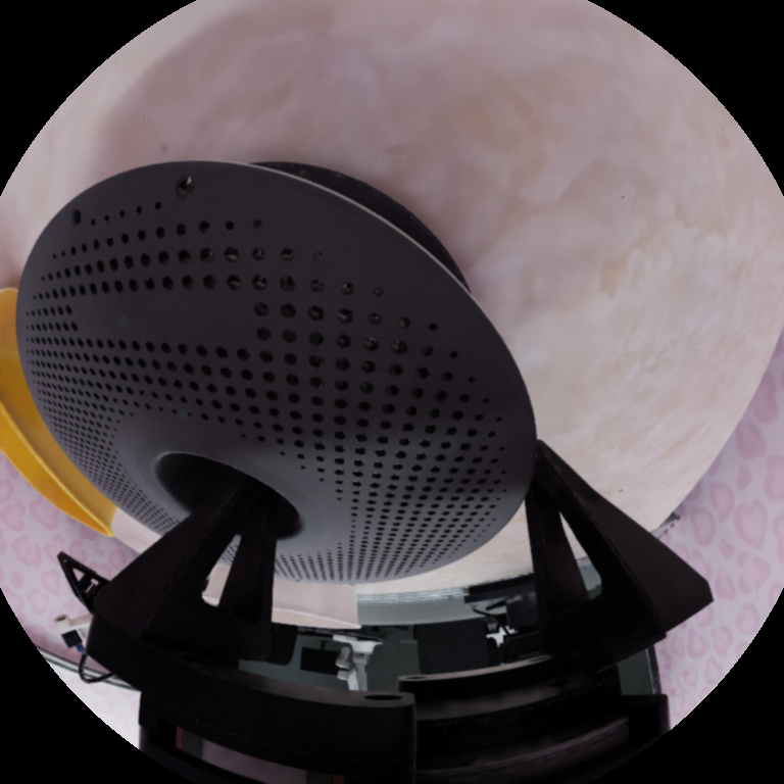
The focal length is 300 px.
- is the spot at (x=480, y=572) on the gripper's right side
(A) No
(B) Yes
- B
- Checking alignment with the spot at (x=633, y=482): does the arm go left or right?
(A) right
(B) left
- A
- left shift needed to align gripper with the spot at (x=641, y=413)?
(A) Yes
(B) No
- B
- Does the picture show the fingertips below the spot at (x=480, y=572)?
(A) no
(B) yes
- A
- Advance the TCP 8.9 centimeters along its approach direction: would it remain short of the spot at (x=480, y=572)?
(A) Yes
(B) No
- B
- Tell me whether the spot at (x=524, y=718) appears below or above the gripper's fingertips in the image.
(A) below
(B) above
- A
